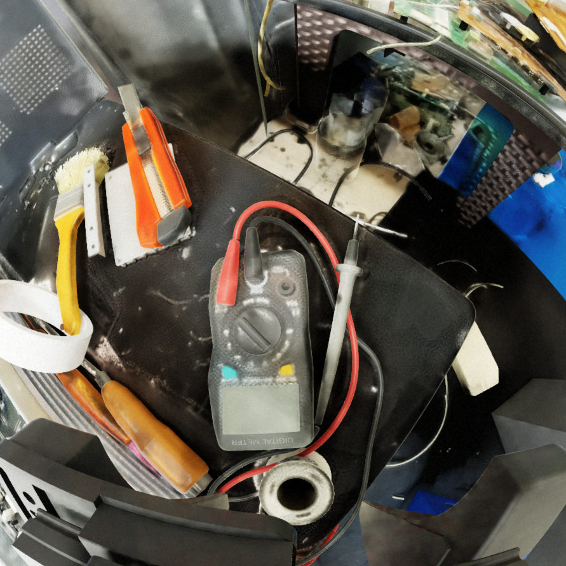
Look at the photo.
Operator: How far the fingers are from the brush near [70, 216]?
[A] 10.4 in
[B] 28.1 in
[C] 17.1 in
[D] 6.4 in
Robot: [A] 10.4 in
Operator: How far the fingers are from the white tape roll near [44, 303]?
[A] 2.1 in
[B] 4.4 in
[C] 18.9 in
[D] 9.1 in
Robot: [D] 9.1 in
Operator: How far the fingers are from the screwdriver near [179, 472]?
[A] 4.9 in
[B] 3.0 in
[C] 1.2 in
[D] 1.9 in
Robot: [B] 3.0 in
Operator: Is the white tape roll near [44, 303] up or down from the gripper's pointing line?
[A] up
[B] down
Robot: [A] up
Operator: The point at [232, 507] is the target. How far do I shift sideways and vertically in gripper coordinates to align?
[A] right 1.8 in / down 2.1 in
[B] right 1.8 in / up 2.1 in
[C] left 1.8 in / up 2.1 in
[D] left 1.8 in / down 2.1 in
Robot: [D] left 1.8 in / down 2.1 in
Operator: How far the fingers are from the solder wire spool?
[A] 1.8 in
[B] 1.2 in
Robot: [B] 1.2 in
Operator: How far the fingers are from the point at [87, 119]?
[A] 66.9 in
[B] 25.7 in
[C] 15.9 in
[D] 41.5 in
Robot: [C] 15.9 in
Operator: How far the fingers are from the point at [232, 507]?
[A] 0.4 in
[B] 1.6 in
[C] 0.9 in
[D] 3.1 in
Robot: [D] 3.1 in
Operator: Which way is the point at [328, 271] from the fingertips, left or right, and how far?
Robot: right 0.7 in
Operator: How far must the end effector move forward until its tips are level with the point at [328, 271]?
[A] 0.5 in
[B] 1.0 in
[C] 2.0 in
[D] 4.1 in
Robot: [D] 4.1 in
